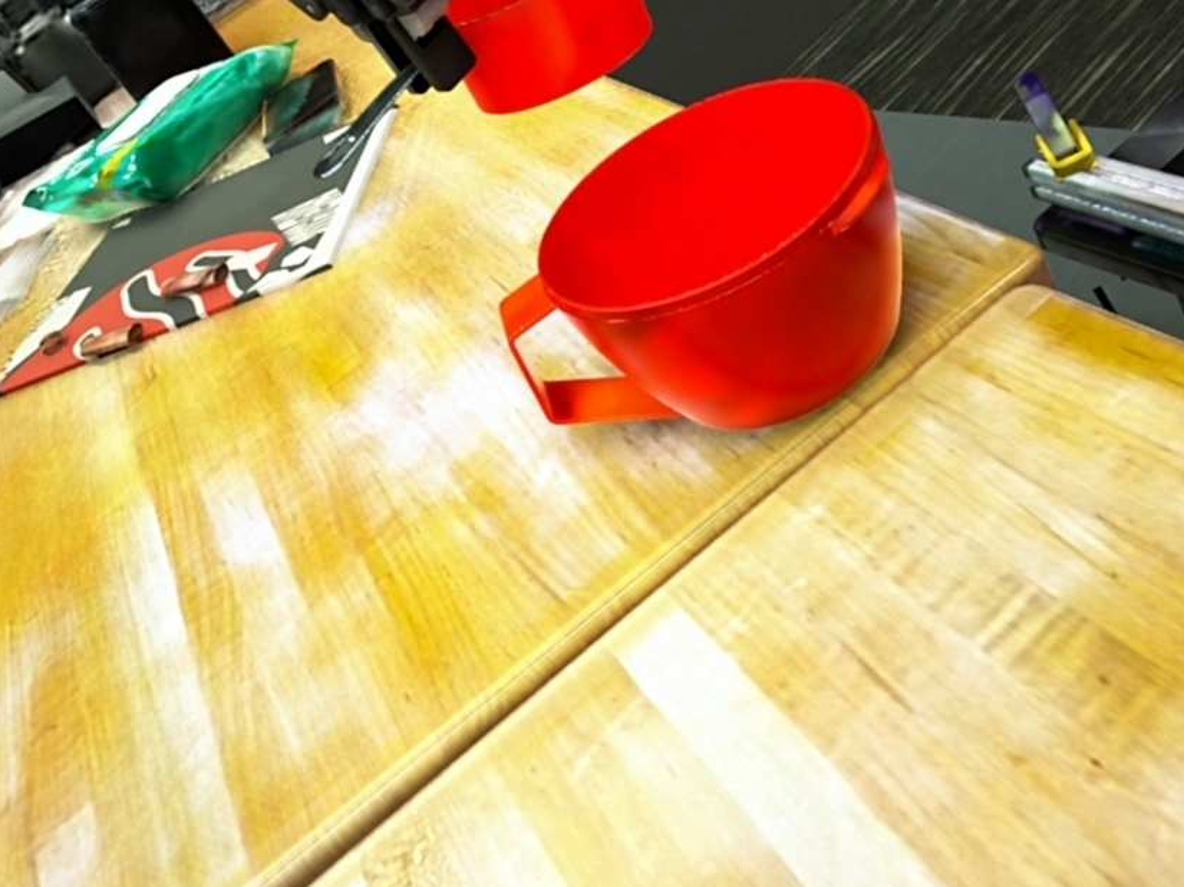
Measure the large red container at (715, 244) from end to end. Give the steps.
Real span ≈ 15.0 cm
Opposite edges: (502, 323), (898, 219)
Apparent span = √((898 - 502)² + (323 - 219)²) = 409 px
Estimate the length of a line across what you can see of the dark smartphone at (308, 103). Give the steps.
Real span ≈ 7.6 cm
Opposite edges: (262, 132), (342, 84)
Apparent span = √((342 - 262)² + (132 - 84)²) = 93 px
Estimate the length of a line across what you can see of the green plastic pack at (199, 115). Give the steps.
Real span ≈ 24.8 cm
Opposite edges: (73, 218), (295, 38)
Apparent span = √((295 - 73)² + (218 - 38)²) = 286 px
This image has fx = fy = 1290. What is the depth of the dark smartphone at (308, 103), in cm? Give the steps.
Distance from the camera = focal length × real span / apparent span = 1290 × 7.6 / 93 = 105.4 cm
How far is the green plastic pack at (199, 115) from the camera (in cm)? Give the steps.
Distance from the camera = focal length × real span / apparent span = 1290 × 24.8 / 286 = 111.9 cm
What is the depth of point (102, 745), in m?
0.529
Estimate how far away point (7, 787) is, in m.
0.538
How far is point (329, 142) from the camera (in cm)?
98.3
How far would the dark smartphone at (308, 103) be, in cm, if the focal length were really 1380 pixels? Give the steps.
Distance from the camera = focal length × real span / apparent span = 1380 × 7.6 / 93 = 112.8 cm
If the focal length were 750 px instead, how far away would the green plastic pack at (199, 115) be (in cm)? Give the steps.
Distance from the camera = focal length × real span / apparent span = 750 × 24.8 / 286 = 65.0 cm
